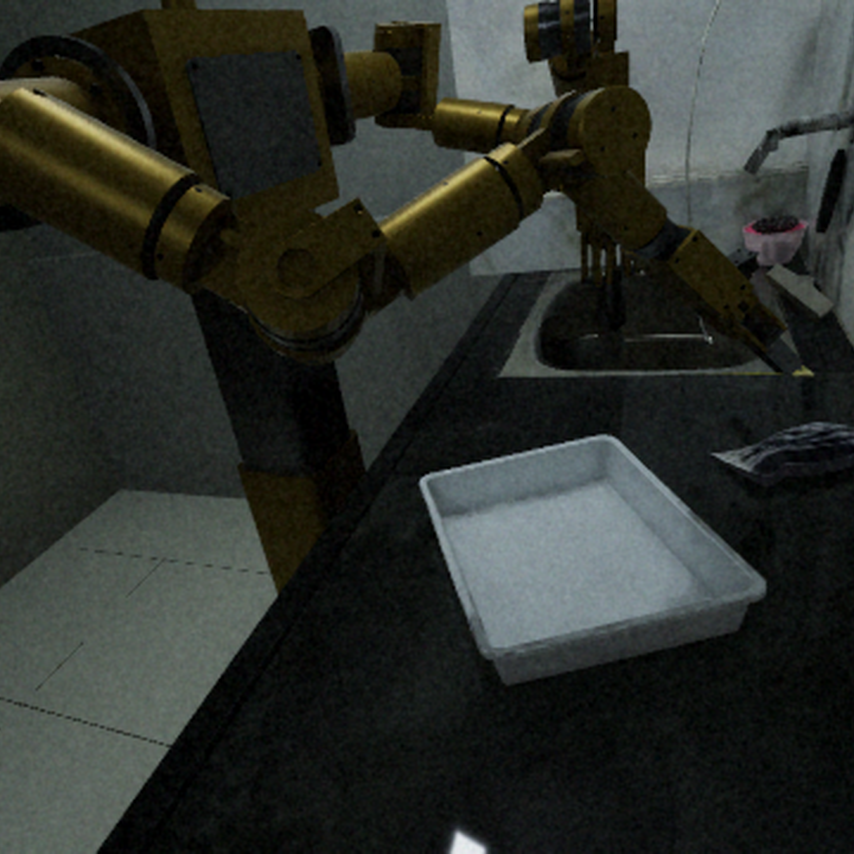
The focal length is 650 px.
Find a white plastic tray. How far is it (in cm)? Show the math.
Pixel: (563, 596)
Edge pixels: (453, 583), (705, 524)
Span in pixels = sqrt((705 - 453)^2 + (583 - 524)^2) = 259 px
Physical span ≈ 24.3 cm
Depth = focal length * physical span / span in pixels = 650 * 24.3 / 259 = 61.0 cm
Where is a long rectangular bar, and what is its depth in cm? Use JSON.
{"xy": [798, 295], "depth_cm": 115.9}
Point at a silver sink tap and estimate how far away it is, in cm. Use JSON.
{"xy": [850, 117], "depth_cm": 100.6}
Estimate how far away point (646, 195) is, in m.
0.59
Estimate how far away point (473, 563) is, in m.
0.70
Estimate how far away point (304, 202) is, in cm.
93.0
